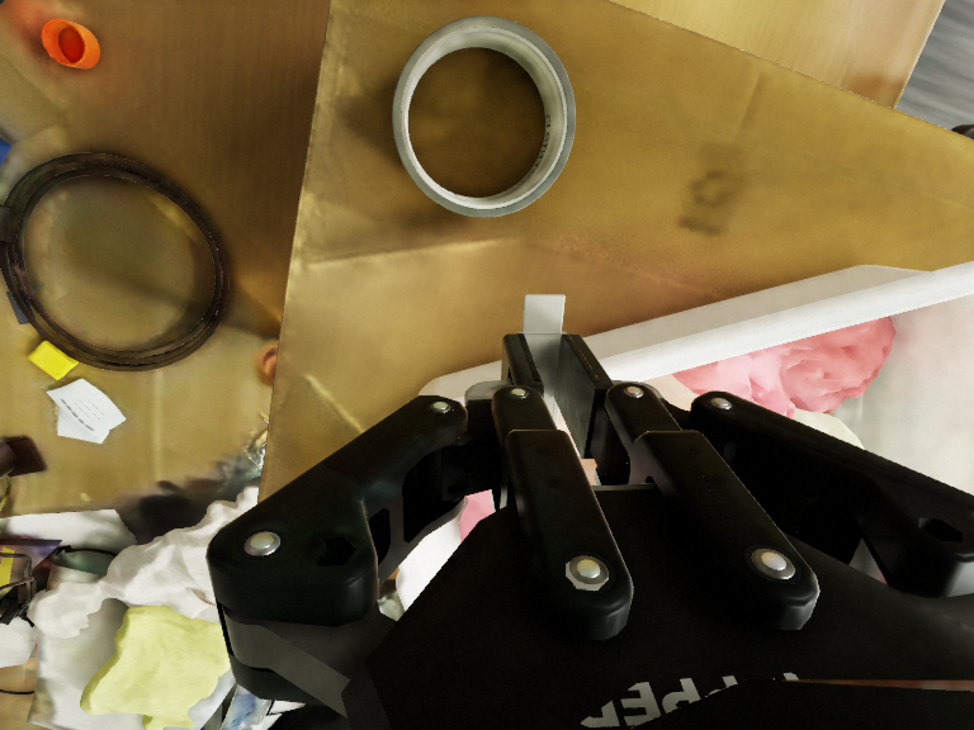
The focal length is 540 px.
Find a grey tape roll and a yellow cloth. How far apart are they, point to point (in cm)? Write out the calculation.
Grey tape roll: pixel (495, 27), depth ~ 24.4 cm
Yellow cloth: pixel (176, 650), depth ~ 68.2 cm
Gap across the image ~ 64.5 cm
Depth gap = 68.2 - 24.4 = 43.8 cm
Straight-line distance = sqrt(gap across the image**2 + depth gap**2) = sqrt(64.5**2 + 43.8**2) = 78.0 cm
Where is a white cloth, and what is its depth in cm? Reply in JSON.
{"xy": [185, 562], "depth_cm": 63.0}
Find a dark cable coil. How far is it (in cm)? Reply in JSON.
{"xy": [24, 316], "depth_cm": 56.6}
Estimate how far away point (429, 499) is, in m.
0.121
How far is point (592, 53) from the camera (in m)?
0.292
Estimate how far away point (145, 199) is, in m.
0.536
